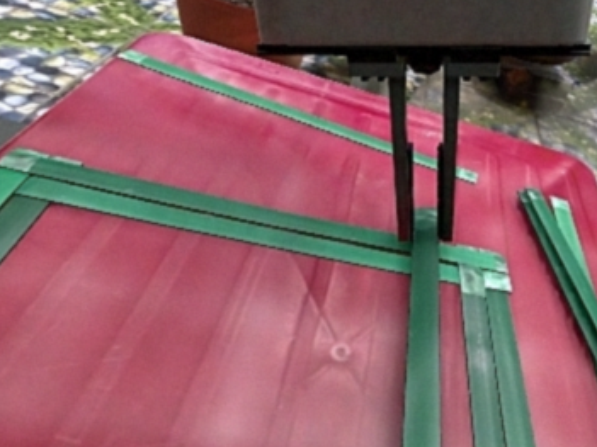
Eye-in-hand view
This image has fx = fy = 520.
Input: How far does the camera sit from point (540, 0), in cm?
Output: Approximately 22.7 cm
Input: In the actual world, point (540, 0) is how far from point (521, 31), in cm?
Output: Approximately 1.4 cm
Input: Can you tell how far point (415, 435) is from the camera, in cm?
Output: Approximately 19.5 cm
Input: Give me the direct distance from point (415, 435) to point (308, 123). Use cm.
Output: Approximately 26.3 cm
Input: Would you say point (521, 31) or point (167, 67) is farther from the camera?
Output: Point (167, 67)
